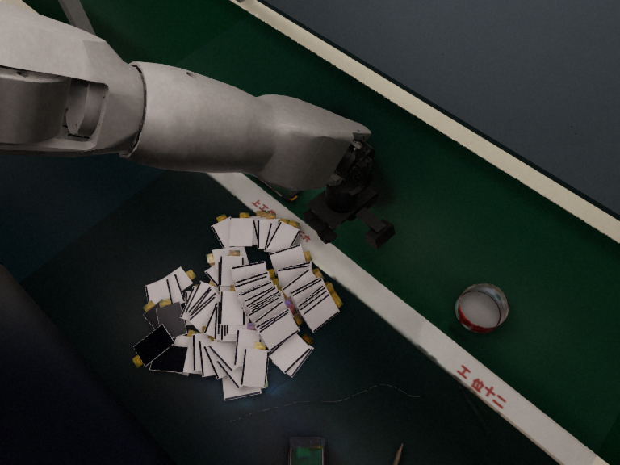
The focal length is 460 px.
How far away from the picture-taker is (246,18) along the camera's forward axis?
4.123 ft

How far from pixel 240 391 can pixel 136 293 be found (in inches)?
10.97

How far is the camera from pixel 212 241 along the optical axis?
3.048ft

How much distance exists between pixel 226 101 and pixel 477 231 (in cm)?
64.7

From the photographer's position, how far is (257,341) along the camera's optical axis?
818mm

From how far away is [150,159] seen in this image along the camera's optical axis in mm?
456

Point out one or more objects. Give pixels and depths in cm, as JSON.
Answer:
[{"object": "white rectangular panel", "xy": [287, 328], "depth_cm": 82.2}]

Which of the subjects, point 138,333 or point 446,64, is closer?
point 446,64

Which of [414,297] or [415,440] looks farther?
[414,297]

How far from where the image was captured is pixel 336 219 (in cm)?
75.5

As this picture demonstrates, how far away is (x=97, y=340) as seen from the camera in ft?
2.733

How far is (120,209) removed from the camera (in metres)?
0.965

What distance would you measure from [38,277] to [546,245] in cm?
100.7

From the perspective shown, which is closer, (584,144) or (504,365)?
(584,144)

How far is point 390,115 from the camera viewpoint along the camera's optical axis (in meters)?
1.090

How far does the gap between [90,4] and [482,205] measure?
1178 mm

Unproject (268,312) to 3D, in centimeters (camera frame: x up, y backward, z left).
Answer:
(-14.1, -81.5, 7.4)

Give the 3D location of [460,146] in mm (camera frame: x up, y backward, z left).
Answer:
(196, -1046, -343)
